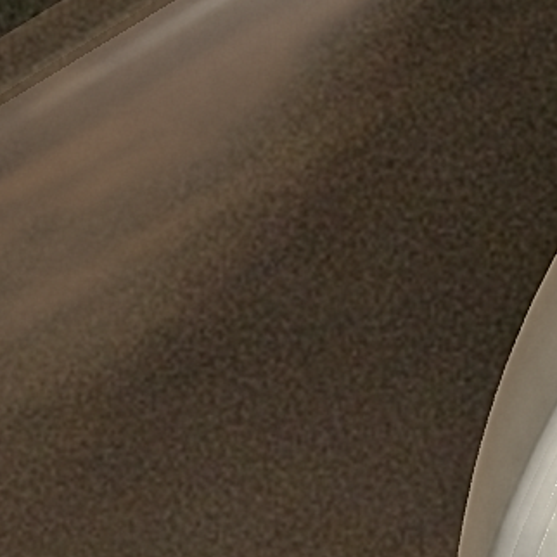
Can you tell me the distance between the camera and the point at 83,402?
151 millimetres

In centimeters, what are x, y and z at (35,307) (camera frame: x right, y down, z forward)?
(-2.5, 0.3, 14.6)

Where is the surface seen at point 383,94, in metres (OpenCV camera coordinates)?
(0.011, -0.019, 0.139)

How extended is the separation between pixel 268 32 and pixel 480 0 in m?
0.02

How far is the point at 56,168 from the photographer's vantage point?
14.0cm

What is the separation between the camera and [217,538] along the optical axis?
16.1 cm

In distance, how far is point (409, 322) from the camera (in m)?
0.15

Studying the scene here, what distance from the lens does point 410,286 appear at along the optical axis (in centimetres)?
14.9

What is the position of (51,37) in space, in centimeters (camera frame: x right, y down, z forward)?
(-2.3, -2.4, 14.4)

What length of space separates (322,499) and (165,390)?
0.078 feet

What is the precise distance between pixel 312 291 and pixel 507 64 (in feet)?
0.10

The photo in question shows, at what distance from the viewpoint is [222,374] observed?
0.15m

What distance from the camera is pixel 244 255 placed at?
146 millimetres

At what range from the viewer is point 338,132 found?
14.1 cm

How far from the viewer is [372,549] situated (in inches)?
6.47

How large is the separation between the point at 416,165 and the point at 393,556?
0.166 ft
